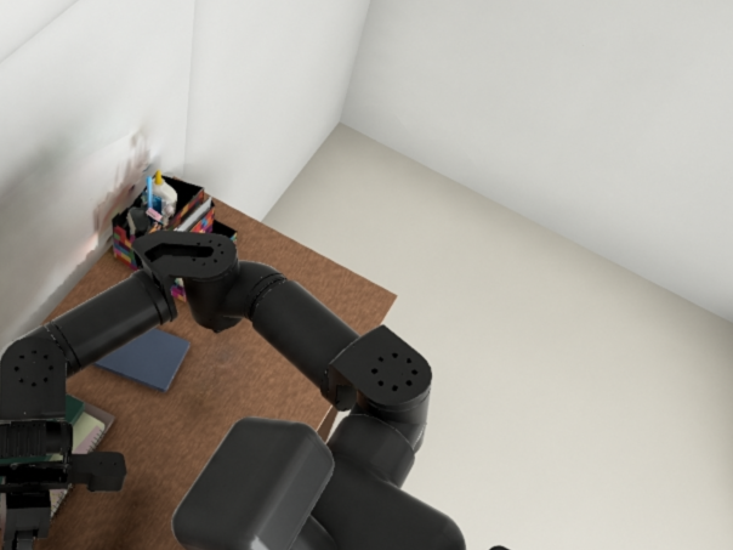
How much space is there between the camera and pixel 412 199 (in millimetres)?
2939

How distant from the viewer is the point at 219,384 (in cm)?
158.7

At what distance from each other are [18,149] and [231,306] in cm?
39.3

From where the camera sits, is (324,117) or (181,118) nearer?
(181,118)

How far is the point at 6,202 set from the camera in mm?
1336

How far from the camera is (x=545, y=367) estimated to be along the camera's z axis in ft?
8.764

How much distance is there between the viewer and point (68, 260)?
1632mm

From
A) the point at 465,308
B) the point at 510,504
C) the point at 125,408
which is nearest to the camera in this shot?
the point at 125,408

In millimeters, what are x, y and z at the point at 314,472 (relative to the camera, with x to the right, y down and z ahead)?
(-50, 190, 887)

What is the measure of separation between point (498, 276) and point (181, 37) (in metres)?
1.482

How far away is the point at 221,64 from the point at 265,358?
0.624 m

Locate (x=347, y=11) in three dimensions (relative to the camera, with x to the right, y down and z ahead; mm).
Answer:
(-51, -718, 2515)

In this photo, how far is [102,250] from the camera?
1.752m

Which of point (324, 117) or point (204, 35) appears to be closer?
point (204, 35)

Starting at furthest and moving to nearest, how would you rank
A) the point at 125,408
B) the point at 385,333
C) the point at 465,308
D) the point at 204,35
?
the point at 465,308, the point at 204,35, the point at 125,408, the point at 385,333

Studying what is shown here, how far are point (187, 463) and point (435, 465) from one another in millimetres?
1055

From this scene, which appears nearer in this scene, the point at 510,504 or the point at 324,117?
the point at 510,504

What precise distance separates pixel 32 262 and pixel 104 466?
45.2cm

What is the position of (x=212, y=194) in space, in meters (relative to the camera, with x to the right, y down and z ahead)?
(-0.370, -0.193, 2.215)

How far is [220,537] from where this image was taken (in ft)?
2.719

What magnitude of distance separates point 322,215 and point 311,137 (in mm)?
241

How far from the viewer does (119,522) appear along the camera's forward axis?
55.73 inches

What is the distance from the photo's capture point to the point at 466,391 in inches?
101.13
